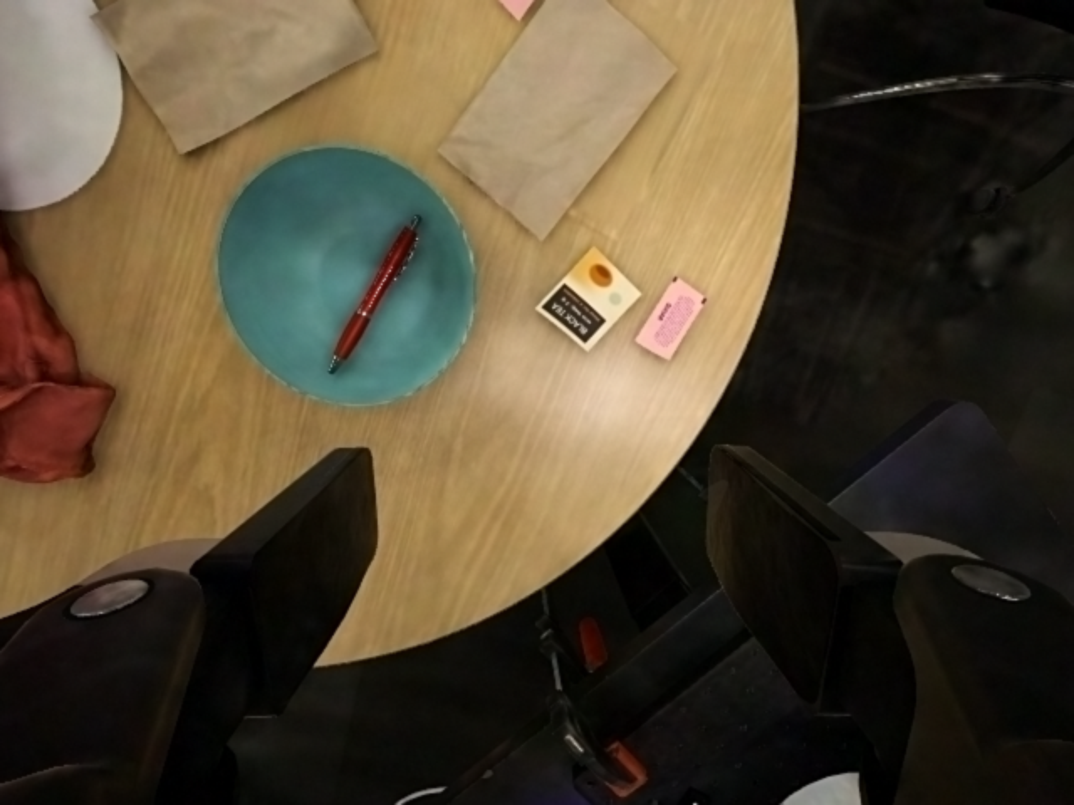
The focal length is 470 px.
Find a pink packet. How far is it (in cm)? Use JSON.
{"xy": [668, 331], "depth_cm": 39.6}
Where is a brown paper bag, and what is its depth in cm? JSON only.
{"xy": [537, 173], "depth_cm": 37.0}
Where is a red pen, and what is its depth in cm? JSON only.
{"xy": [359, 326], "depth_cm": 35.5}
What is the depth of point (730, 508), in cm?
7.5
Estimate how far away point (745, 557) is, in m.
0.07
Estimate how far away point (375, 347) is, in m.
0.39
